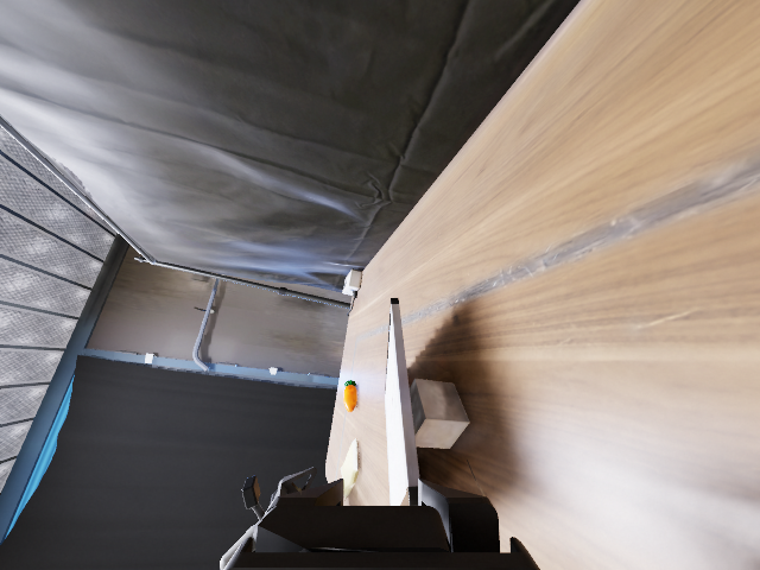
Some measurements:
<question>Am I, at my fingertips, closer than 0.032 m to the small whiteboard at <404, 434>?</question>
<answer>No</answer>
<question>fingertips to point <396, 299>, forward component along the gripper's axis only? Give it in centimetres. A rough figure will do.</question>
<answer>About 16 cm</answer>
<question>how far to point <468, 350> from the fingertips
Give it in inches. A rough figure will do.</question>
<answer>About 8 in</answer>
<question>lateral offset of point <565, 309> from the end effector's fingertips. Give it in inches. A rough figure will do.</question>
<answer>Right by 6 in</answer>
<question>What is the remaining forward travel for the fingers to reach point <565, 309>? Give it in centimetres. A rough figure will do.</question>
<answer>About 3 cm</answer>
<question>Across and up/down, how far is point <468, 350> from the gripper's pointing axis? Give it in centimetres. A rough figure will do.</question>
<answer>Right by 11 cm; up by 8 cm</answer>
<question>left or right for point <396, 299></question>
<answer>Right</answer>
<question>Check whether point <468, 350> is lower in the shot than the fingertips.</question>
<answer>No</answer>
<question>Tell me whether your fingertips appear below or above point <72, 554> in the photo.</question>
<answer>Above</answer>
